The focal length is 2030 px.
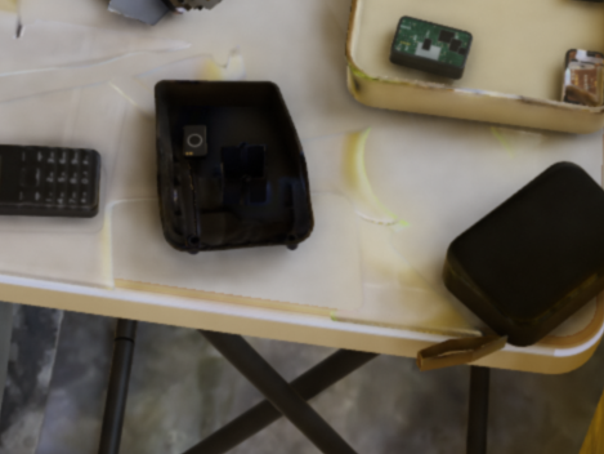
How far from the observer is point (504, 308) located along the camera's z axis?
129.7 cm

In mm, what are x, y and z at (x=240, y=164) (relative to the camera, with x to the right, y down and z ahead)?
(-42, -42, 1365)

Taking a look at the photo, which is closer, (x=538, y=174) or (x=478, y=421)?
(x=538, y=174)

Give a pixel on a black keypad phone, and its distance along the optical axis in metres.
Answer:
(71, 174), 1.356 metres

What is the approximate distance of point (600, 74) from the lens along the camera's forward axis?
4.635 feet

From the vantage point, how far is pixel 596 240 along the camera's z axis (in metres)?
1.325

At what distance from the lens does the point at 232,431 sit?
5.964ft

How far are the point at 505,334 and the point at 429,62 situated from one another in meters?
0.213

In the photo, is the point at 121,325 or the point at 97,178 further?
the point at 121,325

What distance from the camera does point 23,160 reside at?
1359mm

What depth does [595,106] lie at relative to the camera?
1.400 meters

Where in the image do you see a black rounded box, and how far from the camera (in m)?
(540, 288), 1.305 m

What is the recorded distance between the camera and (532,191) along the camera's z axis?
1.341m

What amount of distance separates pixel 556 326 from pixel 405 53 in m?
0.226

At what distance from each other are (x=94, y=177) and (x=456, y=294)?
25.4cm

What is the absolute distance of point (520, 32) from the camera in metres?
1.445

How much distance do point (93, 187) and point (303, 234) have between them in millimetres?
145

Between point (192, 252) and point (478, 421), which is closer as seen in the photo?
point (192, 252)

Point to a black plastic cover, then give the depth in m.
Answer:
(269, 188), 1.365 m

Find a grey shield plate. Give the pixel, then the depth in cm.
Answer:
[135, 5], 142.7 cm

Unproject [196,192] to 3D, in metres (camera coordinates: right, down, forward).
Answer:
(-0.071, -0.023, 1.363)

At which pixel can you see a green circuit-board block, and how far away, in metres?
(408,50), 1.414 metres
